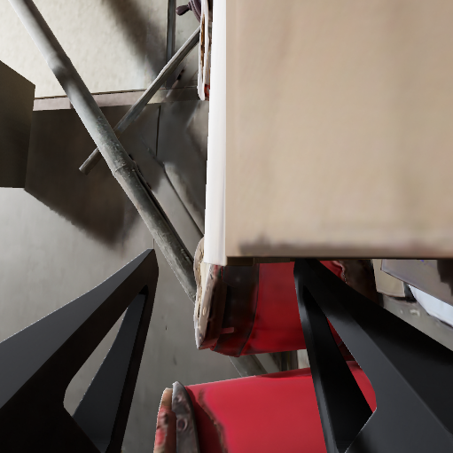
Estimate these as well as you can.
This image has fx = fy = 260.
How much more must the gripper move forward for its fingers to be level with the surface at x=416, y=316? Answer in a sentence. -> Along the gripper's pointing direction, the surface at x=416, y=316 lies ahead of the fingertips by 4.3 inches.
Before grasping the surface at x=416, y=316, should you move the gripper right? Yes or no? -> Yes
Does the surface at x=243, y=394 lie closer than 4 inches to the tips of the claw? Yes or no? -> No
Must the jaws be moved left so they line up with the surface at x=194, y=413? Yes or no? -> Yes
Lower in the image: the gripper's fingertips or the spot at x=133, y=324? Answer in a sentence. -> The spot at x=133, y=324 is lower in the image.
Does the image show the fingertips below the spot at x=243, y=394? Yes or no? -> No.
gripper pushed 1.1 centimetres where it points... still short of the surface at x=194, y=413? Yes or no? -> Yes
